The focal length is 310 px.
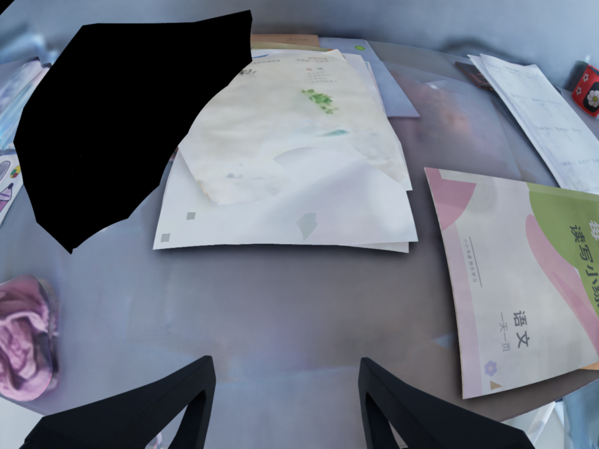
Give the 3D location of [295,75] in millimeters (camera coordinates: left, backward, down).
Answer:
(5, -343, -179)

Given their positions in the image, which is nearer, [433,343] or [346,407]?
[346,407]

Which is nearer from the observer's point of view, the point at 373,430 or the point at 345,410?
the point at 373,430

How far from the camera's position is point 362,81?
1.113 feet

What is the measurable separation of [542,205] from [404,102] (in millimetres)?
210

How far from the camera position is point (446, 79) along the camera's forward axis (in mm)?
414

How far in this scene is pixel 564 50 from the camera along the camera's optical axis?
1.353ft

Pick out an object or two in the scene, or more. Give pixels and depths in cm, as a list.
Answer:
- white sheet (327, 175): 25.6 cm
- white worksheets (480, 61): 42.1 cm
- crumpled cream sheet (246, 145): 27.0 cm

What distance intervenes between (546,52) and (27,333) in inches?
34.53

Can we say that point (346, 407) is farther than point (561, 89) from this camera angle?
No

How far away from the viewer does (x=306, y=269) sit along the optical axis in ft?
0.767

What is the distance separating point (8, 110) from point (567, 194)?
70.5cm

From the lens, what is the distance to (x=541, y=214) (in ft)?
0.842

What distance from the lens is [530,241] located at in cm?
23.5

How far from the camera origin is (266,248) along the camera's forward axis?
0.242 m

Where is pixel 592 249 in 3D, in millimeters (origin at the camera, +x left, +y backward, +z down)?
(-326, -236, 27)

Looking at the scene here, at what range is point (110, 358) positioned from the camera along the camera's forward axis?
7.28 inches

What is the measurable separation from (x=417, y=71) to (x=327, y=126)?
24.6 cm
